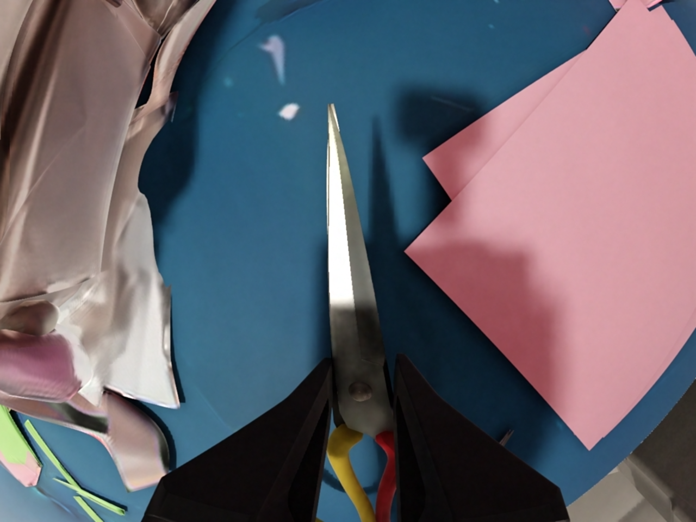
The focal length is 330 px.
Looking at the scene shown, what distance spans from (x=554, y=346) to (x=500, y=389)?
4.0cm

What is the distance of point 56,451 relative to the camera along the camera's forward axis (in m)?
0.182

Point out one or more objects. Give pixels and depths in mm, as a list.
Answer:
- green paper scraps [62, 471]: 183 mm
- scissors [350, 310]: 98 mm
- pink paper sheet [614, 241]: 145 mm

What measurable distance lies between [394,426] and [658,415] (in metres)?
0.275

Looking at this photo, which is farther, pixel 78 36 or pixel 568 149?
pixel 568 149

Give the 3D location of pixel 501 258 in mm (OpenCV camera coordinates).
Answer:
(75, -1, 148)

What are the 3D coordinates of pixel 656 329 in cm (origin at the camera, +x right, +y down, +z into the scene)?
(21.5, 4.8, 15.1)

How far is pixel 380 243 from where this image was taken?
0.155m

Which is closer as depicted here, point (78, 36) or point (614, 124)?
point (78, 36)

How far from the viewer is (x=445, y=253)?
148mm

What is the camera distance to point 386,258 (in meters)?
0.155

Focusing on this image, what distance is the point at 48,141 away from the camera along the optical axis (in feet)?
0.234

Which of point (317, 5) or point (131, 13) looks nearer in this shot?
point (131, 13)

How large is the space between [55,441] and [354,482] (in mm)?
289

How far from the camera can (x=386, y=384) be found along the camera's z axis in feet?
0.337

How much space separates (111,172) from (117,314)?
0.080 m

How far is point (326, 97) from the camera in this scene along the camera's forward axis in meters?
0.147

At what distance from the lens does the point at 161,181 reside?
0.153 meters
